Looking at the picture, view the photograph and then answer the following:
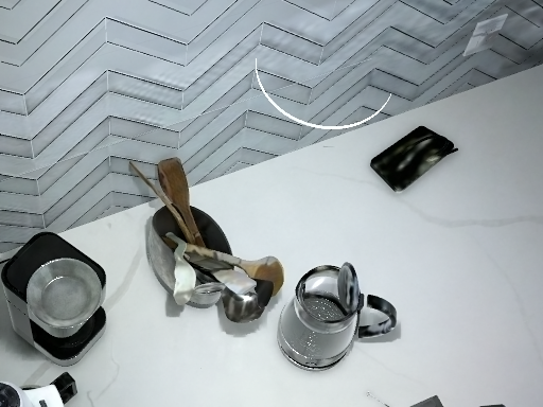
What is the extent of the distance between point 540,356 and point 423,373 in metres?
0.262

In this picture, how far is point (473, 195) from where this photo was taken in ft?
8.106

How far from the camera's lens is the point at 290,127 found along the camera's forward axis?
2.361m

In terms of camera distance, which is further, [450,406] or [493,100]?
[493,100]

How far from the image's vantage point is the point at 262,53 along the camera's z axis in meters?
2.040

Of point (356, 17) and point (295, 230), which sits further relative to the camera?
point (295, 230)

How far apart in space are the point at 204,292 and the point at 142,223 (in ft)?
0.927

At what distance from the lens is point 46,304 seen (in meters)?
1.961

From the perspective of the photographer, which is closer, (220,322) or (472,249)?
(220,322)

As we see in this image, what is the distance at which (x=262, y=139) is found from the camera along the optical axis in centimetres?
235.1

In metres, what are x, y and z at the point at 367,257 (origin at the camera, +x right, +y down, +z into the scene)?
(0.210, 0.117, 2.367)

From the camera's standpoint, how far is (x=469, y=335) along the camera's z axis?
230.8 cm

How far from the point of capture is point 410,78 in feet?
7.927

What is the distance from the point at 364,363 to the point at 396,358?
0.227 ft

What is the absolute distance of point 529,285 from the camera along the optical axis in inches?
93.71

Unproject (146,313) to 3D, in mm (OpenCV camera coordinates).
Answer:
(-259, 228, 2248)

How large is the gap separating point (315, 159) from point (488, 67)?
1.550ft
